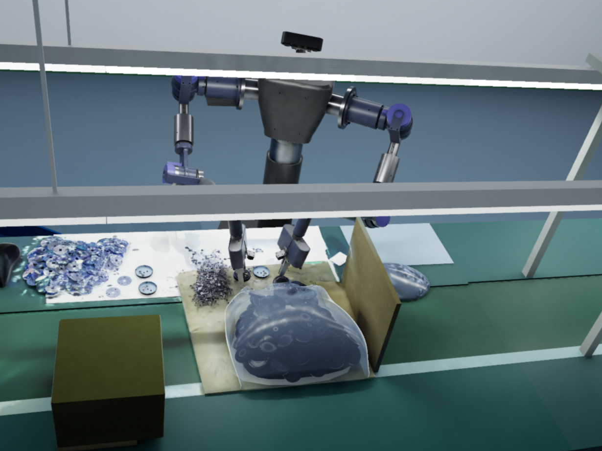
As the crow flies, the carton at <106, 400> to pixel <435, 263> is 1.52 m.
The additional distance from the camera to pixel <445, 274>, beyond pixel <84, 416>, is 0.96 m.
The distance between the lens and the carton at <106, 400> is 1.67 m.
